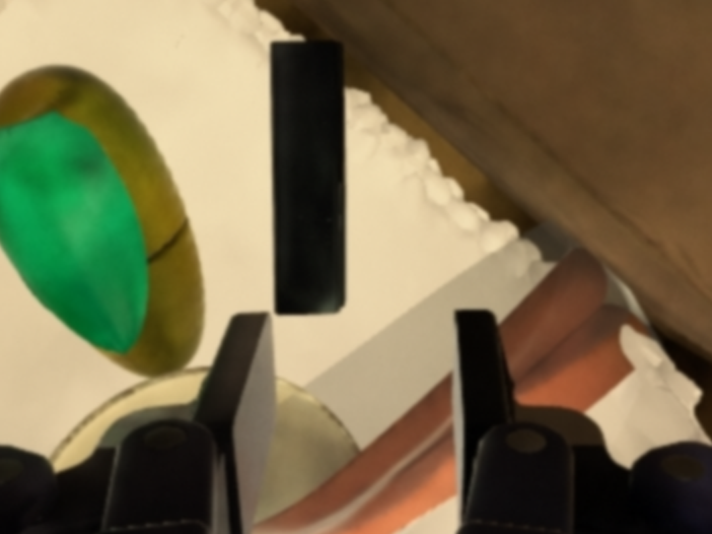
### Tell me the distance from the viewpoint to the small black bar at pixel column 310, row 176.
Approximately 0.241 meters.

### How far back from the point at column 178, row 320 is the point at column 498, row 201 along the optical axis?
by 0.059 meters

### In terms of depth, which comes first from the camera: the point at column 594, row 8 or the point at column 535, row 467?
The point at column 535, row 467.

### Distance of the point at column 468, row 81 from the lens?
That's 0.184 meters.

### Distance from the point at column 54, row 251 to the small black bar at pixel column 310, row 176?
I'd say 0.062 meters.

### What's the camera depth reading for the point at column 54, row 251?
Roughly 0.215 meters from the viewpoint.

